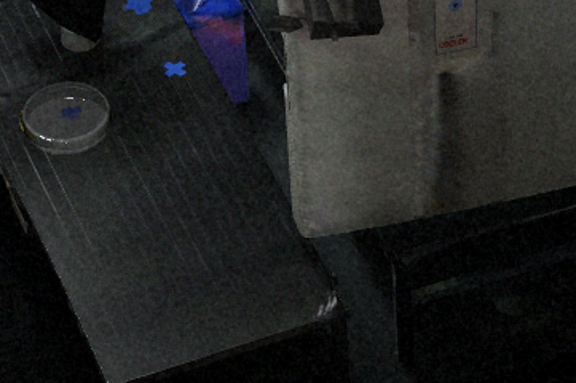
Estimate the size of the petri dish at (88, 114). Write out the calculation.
Actual size ≈ 9.4 cm
Opposite edges: (21, 115), (111, 115)
Apparent size = 111 − 21 = 90 px
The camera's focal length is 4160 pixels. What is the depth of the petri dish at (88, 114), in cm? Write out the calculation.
Depth = focal length × actual size ÷ apparent size = 4160 × 9.4 ÷ 90 = 434.5 cm
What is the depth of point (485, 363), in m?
4.245
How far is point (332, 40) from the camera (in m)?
3.866
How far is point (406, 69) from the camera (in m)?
4.012
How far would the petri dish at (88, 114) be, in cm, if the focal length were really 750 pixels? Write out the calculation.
Depth = focal length × actual size ÷ apparent size = 750 × 9.4 ÷ 90 = 78.3 cm
